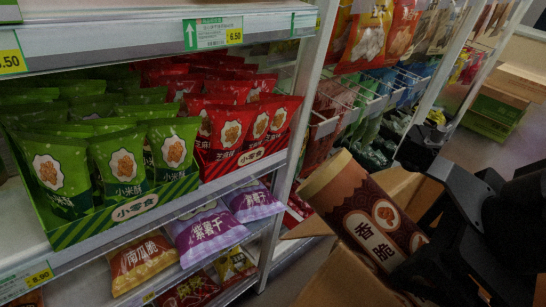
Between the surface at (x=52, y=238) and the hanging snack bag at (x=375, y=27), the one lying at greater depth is the hanging snack bag at (x=375, y=27).
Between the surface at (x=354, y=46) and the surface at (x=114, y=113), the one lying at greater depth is the surface at (x=354, y=46).
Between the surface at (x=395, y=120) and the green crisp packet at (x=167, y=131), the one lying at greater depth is the surface at (x=395, y=120).
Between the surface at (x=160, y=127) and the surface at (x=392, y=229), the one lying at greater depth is the surface at (x=160, y=127).
